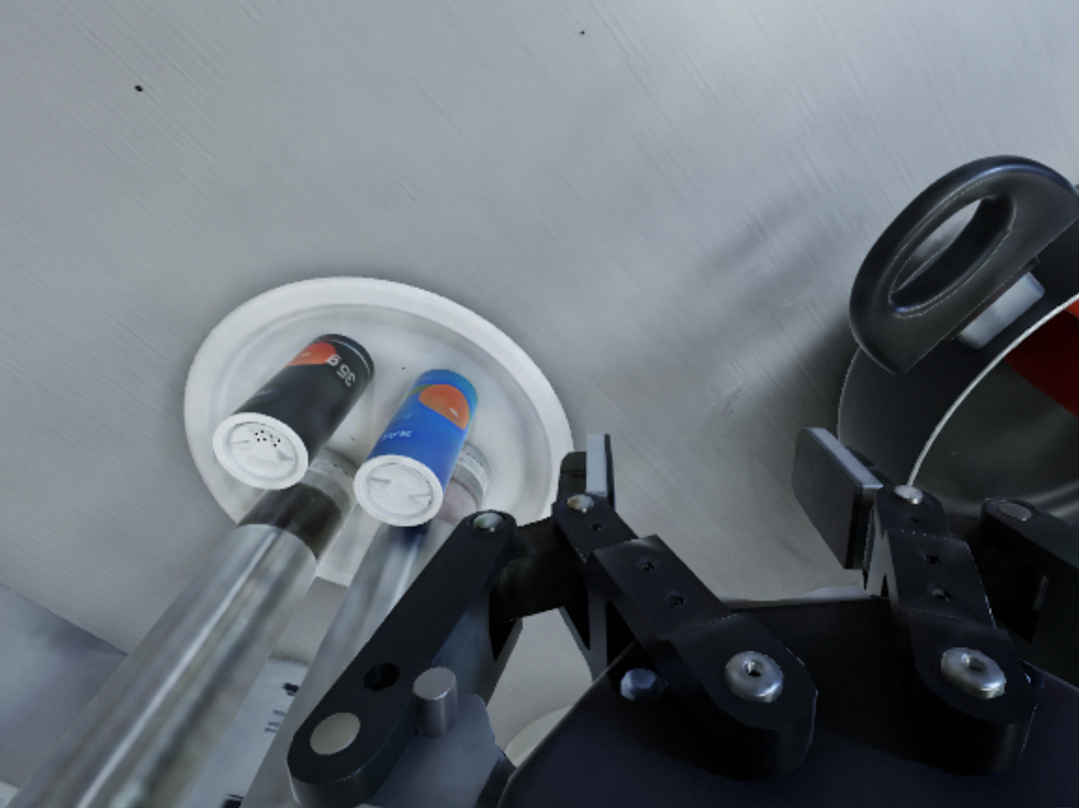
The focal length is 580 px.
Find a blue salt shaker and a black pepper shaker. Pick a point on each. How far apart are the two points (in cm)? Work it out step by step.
Blue salt shaker: at (428, 437), depth ~ 27.8 cm
Black pepper shaker: at (335, 379), depth ~ 29.5 cm
Offset in the image plane ~ 5.9 cm
Depth offset = 29.5 - 27.8 = 1.7 cm
Distance = sqrt(offset in the image plane**2 + depth offset**2) = sqrt(5.9**2 + 1.7**2) = 6.1 cm
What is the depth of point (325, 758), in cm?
6.7
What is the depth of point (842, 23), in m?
0.257
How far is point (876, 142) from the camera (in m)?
0.280
